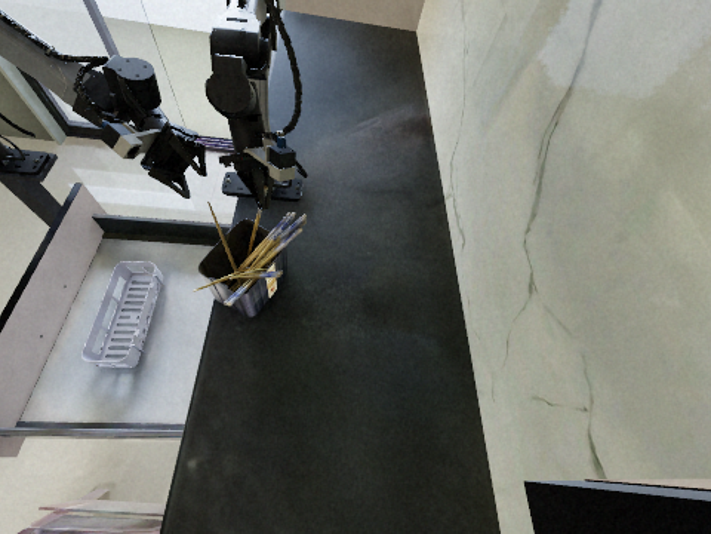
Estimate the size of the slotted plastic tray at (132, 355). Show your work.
Real size ≈ 27.0 cm
Edges: (107, 367), (147, 262)
Apparent size = √((147 − 107)² + (367 − 262)²) = 112 px
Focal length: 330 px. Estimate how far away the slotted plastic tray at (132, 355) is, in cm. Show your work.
Distance from the camera = focal length × real size ÷ apparent size = 330 × 27.0 ÷ 112 = 79.6 cm
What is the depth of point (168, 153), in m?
0.59
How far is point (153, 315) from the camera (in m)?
0.87
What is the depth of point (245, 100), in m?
0.46
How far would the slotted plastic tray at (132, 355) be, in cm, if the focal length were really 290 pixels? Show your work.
Distance from the camera = focal length × real size ÷ apparent size = 290 × 27.0 ÷ 112 = 69.9 cm
